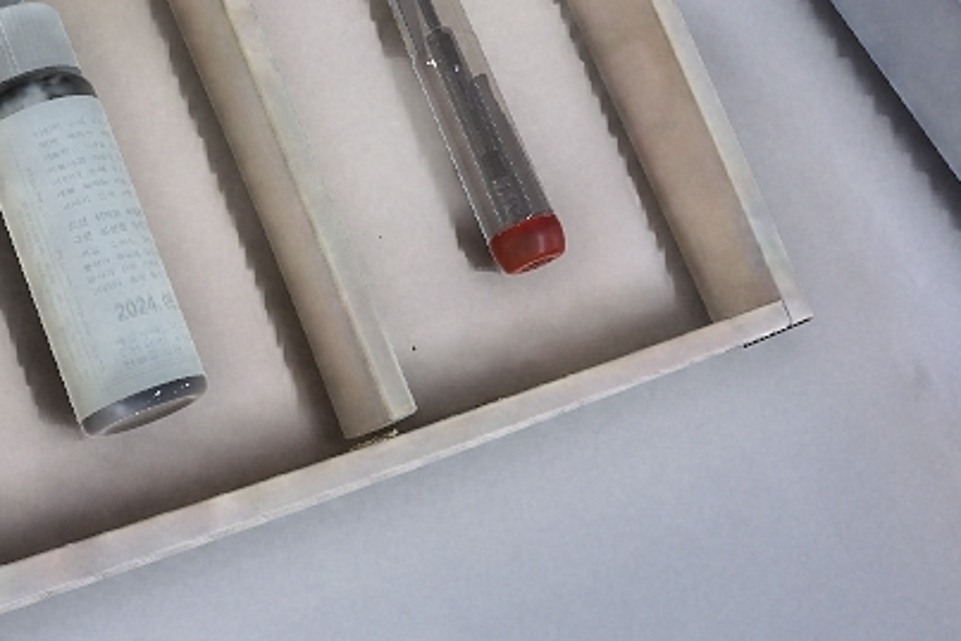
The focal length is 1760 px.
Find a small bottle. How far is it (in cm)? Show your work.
Location: (70, 151)
Endpoints: (24, 76), (151, 423)
Apparent span = sqrt((151 - 24)^2 + (423 - 76)^2) = 370 px
Physical span ≈ 6.6 cm
Depth = focal length * physical span / apparent span = 1760 * 6.6 / 370 = 31.4 cm
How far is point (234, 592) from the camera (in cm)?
32.1
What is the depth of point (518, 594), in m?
0.337
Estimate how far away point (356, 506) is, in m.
0.333
